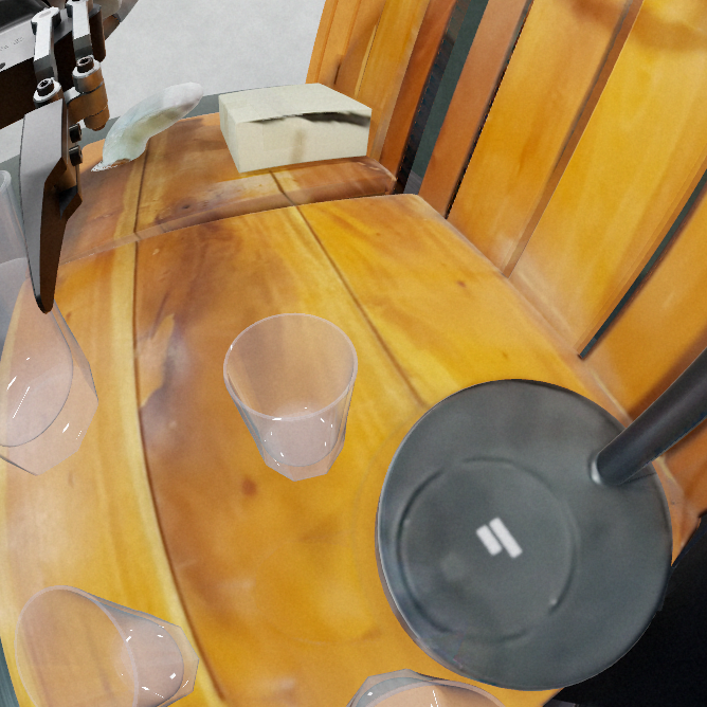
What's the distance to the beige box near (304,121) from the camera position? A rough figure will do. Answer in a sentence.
I'd say 15 inches.

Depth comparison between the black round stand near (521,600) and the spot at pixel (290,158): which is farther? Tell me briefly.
The spot at pixel (290,158), by depth.

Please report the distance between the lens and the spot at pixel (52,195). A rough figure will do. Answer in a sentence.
The depth is 3 inches.

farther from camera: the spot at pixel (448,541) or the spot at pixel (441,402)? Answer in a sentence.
The farther one is the spot at pixel (441,402).

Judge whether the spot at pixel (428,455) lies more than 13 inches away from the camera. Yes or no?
no

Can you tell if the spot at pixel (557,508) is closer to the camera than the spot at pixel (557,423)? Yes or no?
yes

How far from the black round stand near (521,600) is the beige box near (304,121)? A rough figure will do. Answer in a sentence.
It comes to 18 inches.

